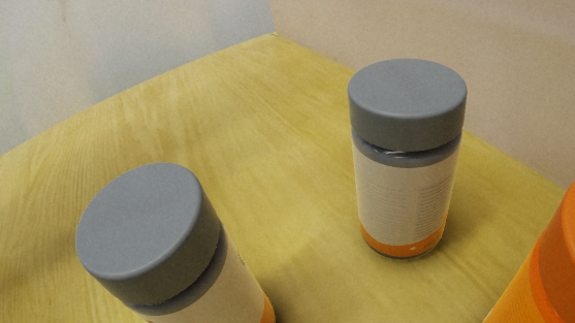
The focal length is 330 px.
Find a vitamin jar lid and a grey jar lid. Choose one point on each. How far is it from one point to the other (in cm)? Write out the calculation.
Vitamin jar lid: at (405, 102), depth ≈ 11.8 cm
Grey jar lid: at (141, 222), depth ≈ 8.5 cm
Gap in the image plane ≈ 9.3 cm
Depth gap = 11.8 − 8.5 = 3.3 cm
Distance = √(gap in the image plane² + depth gap²) = √(9.3² + 3.3²) = 9.9 cm
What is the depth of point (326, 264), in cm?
17.3
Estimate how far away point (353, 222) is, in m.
0.196
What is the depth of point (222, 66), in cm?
42.6
